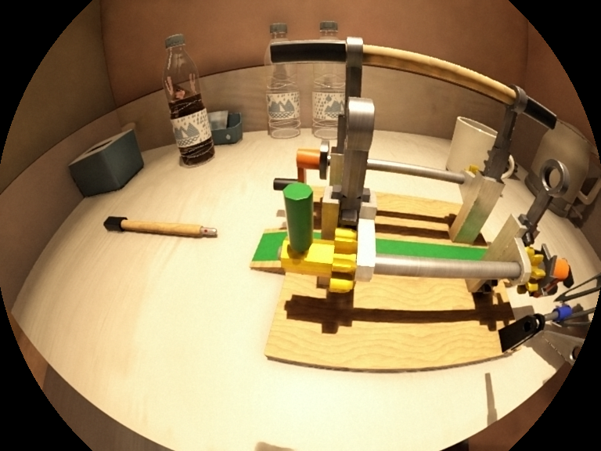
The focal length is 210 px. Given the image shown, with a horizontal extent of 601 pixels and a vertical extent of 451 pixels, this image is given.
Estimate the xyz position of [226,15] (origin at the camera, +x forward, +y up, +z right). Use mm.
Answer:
(264, 438, -154)

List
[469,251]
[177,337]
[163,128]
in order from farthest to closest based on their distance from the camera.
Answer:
1. [163,128]
2. [469,251]
3. [177,337]

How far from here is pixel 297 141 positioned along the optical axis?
1.242 ft

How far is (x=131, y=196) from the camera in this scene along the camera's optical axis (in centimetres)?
27.5

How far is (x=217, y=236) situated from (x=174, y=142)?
41.0 cm

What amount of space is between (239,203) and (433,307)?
8.74 inches

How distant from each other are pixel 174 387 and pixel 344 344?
0.396ft

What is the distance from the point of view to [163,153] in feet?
1.35

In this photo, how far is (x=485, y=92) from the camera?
0.264ft

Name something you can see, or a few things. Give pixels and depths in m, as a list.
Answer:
- blue grey tissue box (114, 166): 0.269 m
- clear bottle (286, 109): 0.349 m
- shaft (473, 270): 0.080 m
- post (365, 120): 0.063 m
- rod (170, 227): 0.197 m

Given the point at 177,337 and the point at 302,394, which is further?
the point at 177,337

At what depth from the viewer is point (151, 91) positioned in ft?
1.19

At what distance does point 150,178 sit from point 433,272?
1.389 ft

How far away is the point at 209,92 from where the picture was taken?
0.37m

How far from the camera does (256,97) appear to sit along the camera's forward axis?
1.271 ft

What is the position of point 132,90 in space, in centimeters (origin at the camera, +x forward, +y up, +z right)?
(34.8, 35.4, -44.1)

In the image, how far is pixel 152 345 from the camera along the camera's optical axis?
11.6 centimetres

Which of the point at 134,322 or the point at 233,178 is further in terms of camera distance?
the point at 233,178
